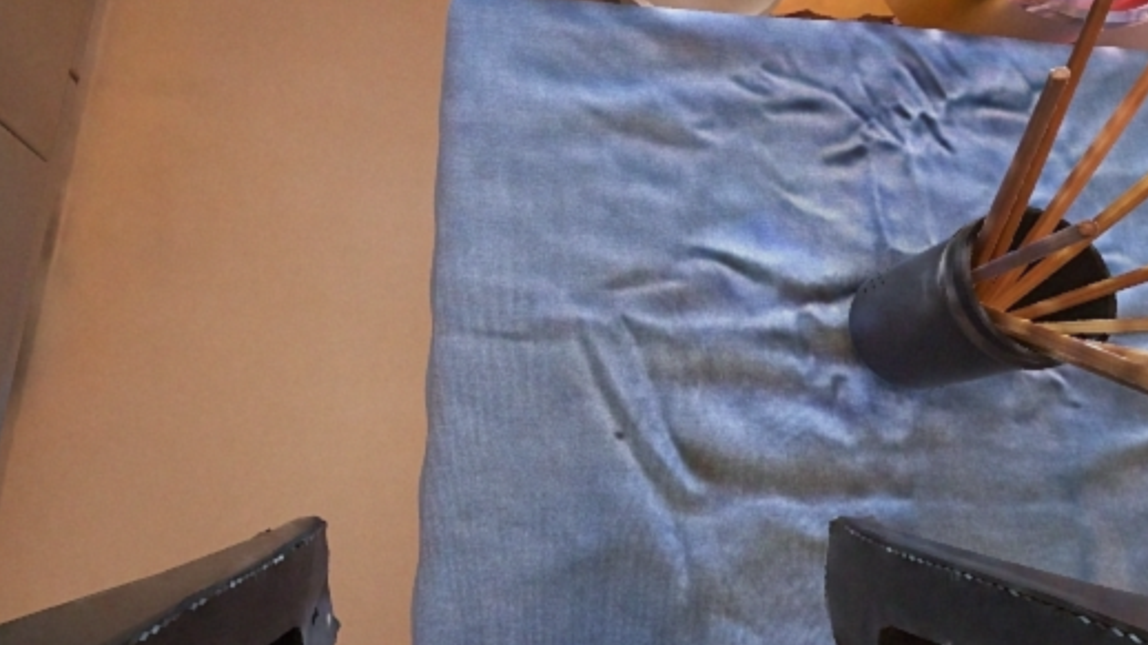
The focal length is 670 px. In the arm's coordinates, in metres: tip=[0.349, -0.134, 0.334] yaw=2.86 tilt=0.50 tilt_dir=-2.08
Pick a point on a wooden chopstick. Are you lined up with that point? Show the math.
Wooden chopstick: pixel (1067, 300)
Spot straight below the gripper: (461, 503)
Gap right in the picture ≈ 0.298 m
Gap up in the picture ≈ 0.099 m
Picture right, in the arm's axes = (cos(yaw), sin(yaw)) = (cos(2.86), sin(2.86)) = (-0.961, 0.278)
Picture up, in the arm's axes = (-sin(yaw), cos(yaw)) = (-0.278, -0.961)
Move = gap right × picture right + gap up × picture up = 0.298 × (-0.961, 0.278) + 0.099 × (-0.278, -0.961) = (-0.314, -0.012) m
Goal = tip + move = (0.349, -0.134) + (-0.314, -0.012) = (0.035, -0.146) m
Length of the move = √((-0.314)² + (-0.012)²) = 0.314 m
Lined up (within 0.02 m)? 0.314 ≥ 0.02, so no
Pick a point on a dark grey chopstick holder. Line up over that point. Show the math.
Dark grey chopstick holder: pixel (925, 318)
Spot straight below the gripper: (461, 503)
Gap right in the picture ≈ 0.239 m
Gap up in the picture ≈ 0.093 m
Picture right, in the arm's axes = (cos(yaw), sin(yaw)) = (cos(2.86), sin(2.86)) = (-0.961, 0.278)
Picture up, in the arm's axes = (-sin(yaw), cos(yaw)) = (-0.278, -0.961)
Move = gap right × picture right + gap up × picture up = 0.239 × (-0.961, 0.278) + 0.093 × (-0.278, -0.961) = (-0.256, -0.023) m
Goal = tip + move = (0.349, -0.134) + (-0.256, -0.023) = (0.093, -0.157) m
Length of the move = √((-0.256)² + (-0.023)²) = 0.257 m
Already lined up (within 0.02 m)? 0.257 ≥ 0.02, so no
